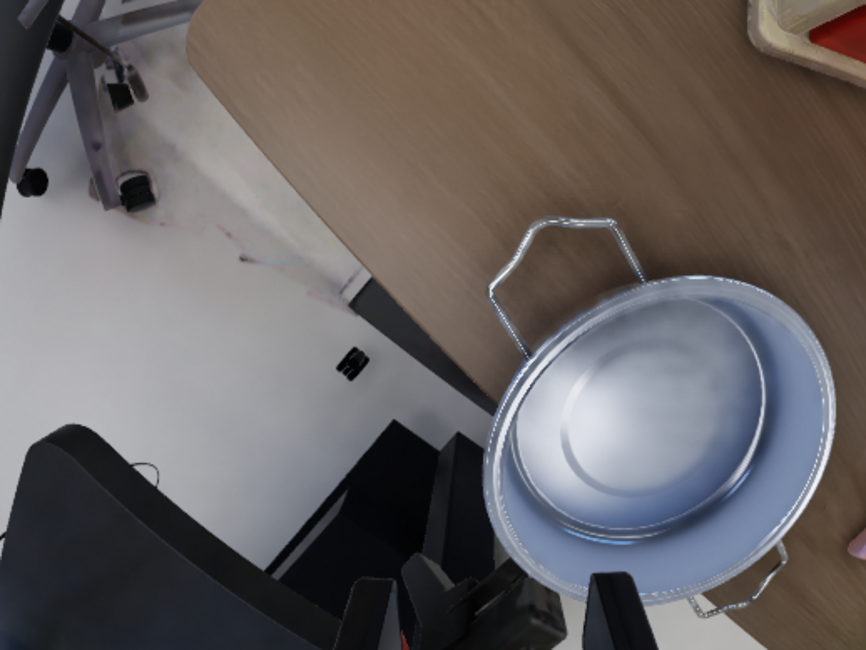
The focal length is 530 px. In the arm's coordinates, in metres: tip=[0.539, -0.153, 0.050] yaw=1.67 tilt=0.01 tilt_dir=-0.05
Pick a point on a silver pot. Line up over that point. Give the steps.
Silver pot: pixel (631, 462)
Spot straight below the gripper: (492, 498)
Gap right in the image: about 0.044 m
Gap up in the image: about -0.006 m (measured parallel to the ground, though from here the point appears above the landing spot)
Image right, in the arm's axes = (cos(yaw), sin(yaw)) = (cos(1.67), sin(1.67)) = (-0.099, 0.995)
Image up, in the arm's axes = (-sin(yaw), cos(yaw)) = (-0.995, -0.099)
Move = gap right * image right + gap up * image up = 0.044 * (-0.099, 0.995) + (-0.006) * (-0.995, -0.099) = (0.002, 0.044) m
Target = tip + move = (0.539, -0.153) + (0.002, 0.044) = (0.541, -0.109) m
Length of the move = sqrt(0.002^2 + 0.044^2) = 0.044 m
Lined up already (within 0.02 m)? 0.044 >= 0.02, so no
